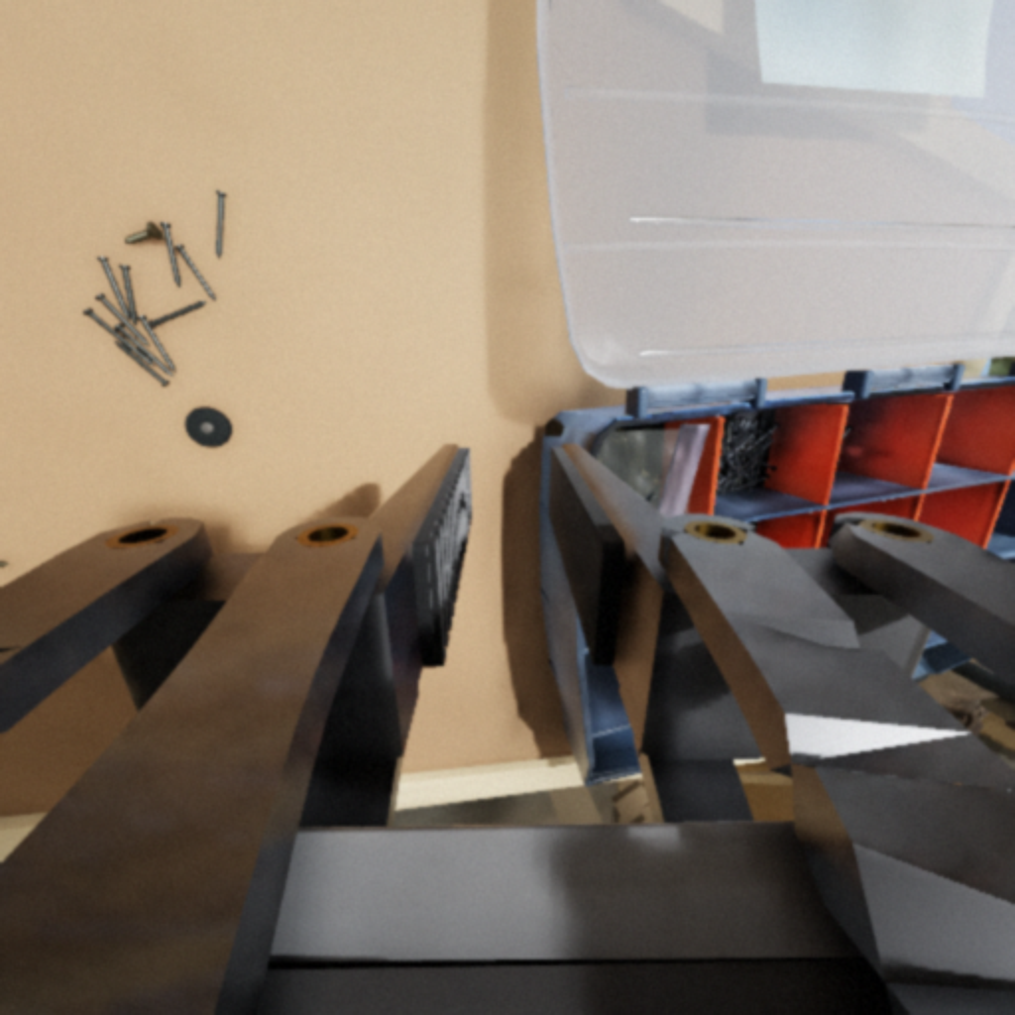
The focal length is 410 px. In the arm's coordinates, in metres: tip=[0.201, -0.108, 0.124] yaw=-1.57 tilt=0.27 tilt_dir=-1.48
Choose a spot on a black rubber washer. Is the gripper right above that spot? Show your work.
Black rubber washer: pixel (215, 433)
Spot straight below the gripper: (461, 438)
Offset right in the image ≈ -0.096 m
Offset up in the image ≈ 0.007 m
Image right, in the arm's axes = (cos(yaw), sin(yaw)) = (cos(-1.57), sin(-1.57)) = (0.001, -1.000)
Image up, in the arm's axes = (-sin(yaw), cos(yaw)) = (1.000, 0.001)
Move = offset right * image right + offset up * image up = -0.096 * (0.001, -1.000) + 0.007 * (1.000, 0.001) = (0.007, 0.096) m
Goal = tip + move = (0.201, -0.108) + (0.007, 0.096) = (0.208, -0.012) m
Length of the move = sqrt(0.007^2 + 0.096^2) = 0.096 m
Lined up (within 0.02 m)? 0.096 >= 0.02, so no
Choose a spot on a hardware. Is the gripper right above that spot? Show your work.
Hardware: pixel (760, 429)
Spot straight below the gripper: (461, 438)
Offset right in the image ≈ 0.138 m
Offset up in the image ≈ 0.003 m
Image right, in the arm's axes = (cos(yaw), sin(yaw)) = (cos(-1.57), sin(-1.57)) = (0.001, -1.000)
Image up, in the arm's axes = (-sin(yaw), cos(yaw)) = (1.000, 0.001)
Move = offset right * image right + offset up * image up = 0.138 * (0.001, -1.000) + 0.003 * (1.000, 0.001) = (0.003, -0.138) m
Goal = tip + move = (0.201, -0.108) + (0.003, -0.138) = (0.204, -0.246) m
Length of the move = sqrt(0.003^2 + (-0.138)^2) = 0.138 m
Lined up (within 0.02 m)? 0.138 >= 0.02, so no
